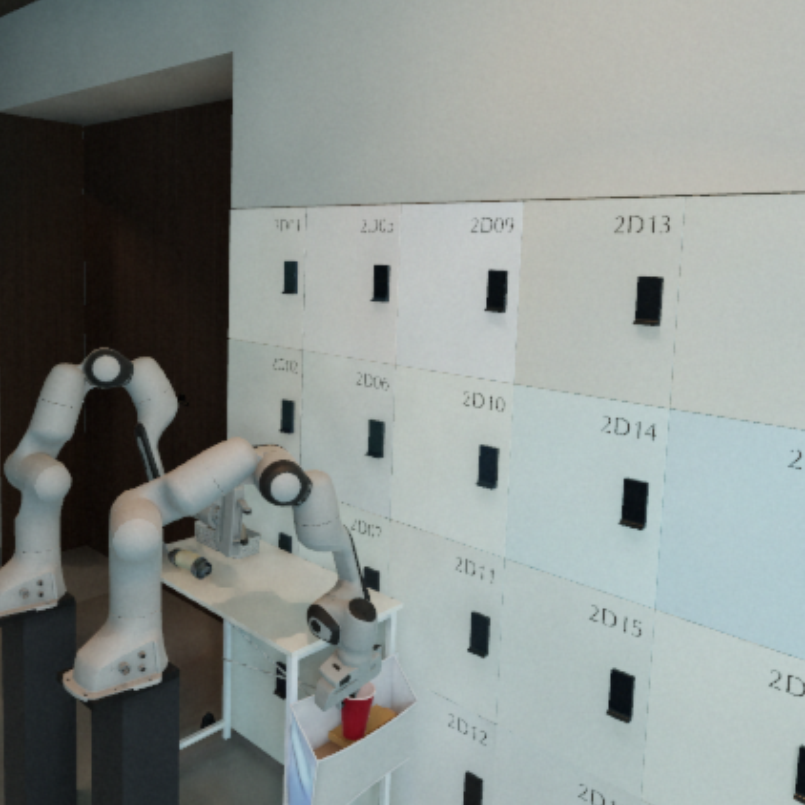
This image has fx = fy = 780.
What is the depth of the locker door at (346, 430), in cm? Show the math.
Actual span ~ 43.7 cm
Edge pixels: (344, 503), (349, 357)
Span in the image = sqrt((349 - 344)**2 + (503 - 357)**2) = 146 px
Distance = focal length * actual span / span in the image = 780 * 43.7 / 146 = 233.5 cm
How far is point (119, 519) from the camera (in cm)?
162.7
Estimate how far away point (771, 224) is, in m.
1.47
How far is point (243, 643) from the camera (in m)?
2.69
